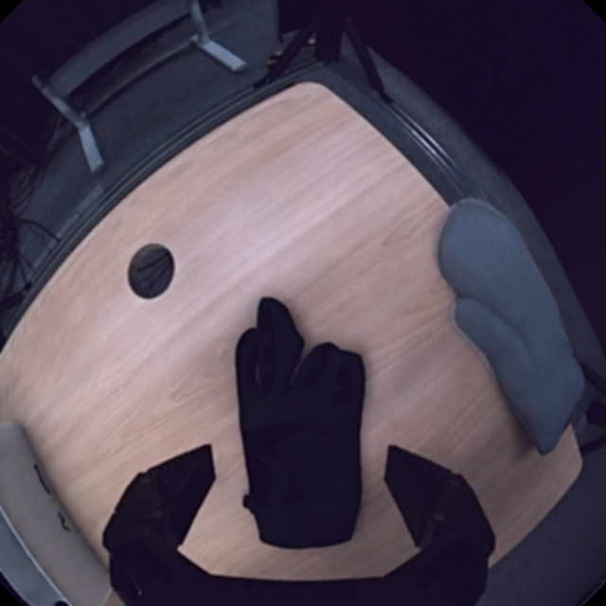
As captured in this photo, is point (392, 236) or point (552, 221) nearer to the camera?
point (392, 236)

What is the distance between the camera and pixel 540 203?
2.714 feet

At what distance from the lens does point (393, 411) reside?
0.691 ft

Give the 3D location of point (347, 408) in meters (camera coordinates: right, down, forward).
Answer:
(0.032, 0.077, 0.197)

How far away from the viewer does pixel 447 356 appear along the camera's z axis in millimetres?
215

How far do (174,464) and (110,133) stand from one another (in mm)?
1425

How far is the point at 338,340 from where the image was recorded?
21.6 cm

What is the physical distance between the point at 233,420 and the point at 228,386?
29 mm

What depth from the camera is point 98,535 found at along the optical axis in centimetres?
19.3

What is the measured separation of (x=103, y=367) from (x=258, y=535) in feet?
0.69

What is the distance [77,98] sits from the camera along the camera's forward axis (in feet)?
3.15

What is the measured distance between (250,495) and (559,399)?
284 millimetres

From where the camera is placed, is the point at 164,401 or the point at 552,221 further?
the point at 552,221

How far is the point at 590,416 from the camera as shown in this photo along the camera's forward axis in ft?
2.45

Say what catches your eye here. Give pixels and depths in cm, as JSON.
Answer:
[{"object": "grey mitten", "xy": [522, 303], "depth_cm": 18.4}]

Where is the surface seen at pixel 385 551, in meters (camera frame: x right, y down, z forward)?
(0.082, 0.245, 0.196)

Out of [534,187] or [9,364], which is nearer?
[9,364]

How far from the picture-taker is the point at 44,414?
0.679ft
